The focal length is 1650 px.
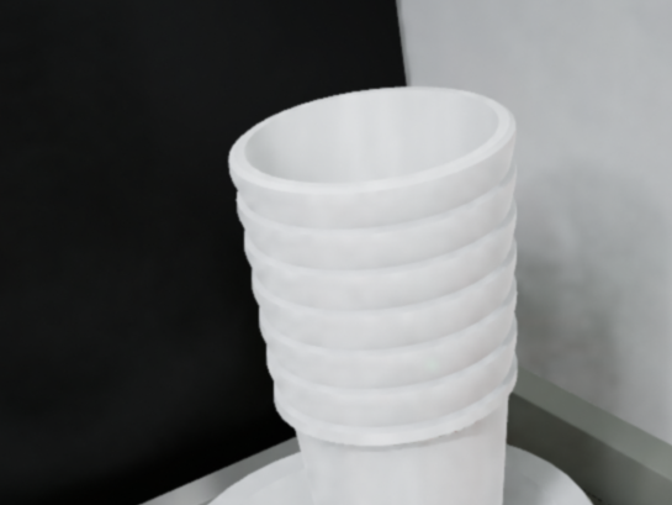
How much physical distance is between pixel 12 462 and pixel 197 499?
7.9cm

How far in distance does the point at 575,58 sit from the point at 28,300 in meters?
0.24

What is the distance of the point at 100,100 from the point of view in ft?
2.14

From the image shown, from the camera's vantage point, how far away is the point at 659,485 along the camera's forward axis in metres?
0.64

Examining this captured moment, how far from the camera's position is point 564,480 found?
608 millimetres

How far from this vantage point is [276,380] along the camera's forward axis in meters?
0.54

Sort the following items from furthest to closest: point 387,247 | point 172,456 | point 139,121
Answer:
point 172,456 > point 139,121 > point 387,247

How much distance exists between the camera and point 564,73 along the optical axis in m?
0.64

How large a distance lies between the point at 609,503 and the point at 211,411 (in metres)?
0.18

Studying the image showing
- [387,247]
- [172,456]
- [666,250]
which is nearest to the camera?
[387,247]

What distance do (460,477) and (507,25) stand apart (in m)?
0.20

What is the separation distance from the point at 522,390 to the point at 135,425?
167 mm

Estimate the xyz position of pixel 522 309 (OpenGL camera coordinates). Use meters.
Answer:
(0.081, -0.025, -0.717)

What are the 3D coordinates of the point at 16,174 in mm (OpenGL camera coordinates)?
(-125, 30, -642)

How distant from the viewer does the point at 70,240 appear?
663 mm

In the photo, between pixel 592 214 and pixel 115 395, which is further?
pixel 115 395

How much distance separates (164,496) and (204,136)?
0.506 feet

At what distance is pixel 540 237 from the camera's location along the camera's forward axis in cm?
68.8

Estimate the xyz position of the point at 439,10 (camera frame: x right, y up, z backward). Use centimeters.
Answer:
(4.4, 10.2, -69.6)

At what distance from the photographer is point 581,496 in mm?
596

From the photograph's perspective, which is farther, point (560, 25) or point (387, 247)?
point (560, 25)

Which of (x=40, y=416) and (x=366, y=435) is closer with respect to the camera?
(x=366, y=435)

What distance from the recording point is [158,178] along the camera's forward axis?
67.6 cm
